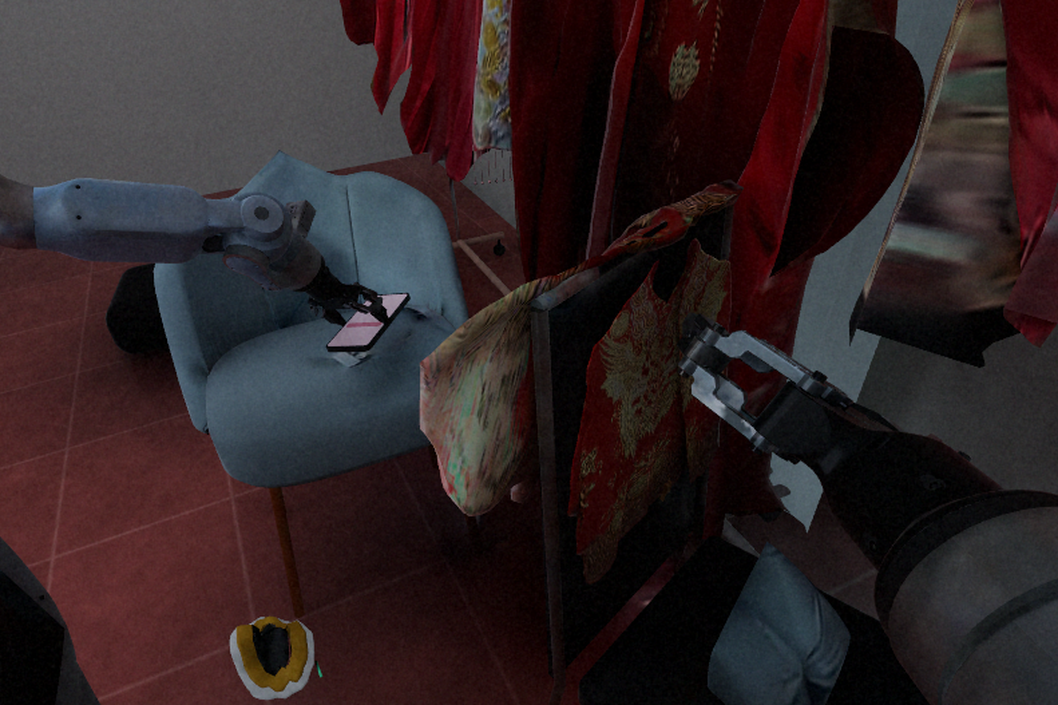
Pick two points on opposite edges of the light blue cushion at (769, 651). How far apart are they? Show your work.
Physical size ≈ 12.8 cm
Edge pixels: (723, 628), (834, 684)
Size in the image = √((834 - 723)² + (684 - 628)²) = 124 px
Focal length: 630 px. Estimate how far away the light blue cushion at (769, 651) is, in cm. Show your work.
Distance = focal length · physical size / size in the image = 630 · 12.8 / 124 = 65.0 cm
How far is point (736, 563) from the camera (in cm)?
81.4
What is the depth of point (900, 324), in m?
0.521
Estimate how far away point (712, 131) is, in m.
0.742
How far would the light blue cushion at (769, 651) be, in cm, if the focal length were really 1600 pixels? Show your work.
Distance = focal length · physical size / size in the image = 1600 · 12.8 / 124 = 165.2 cm
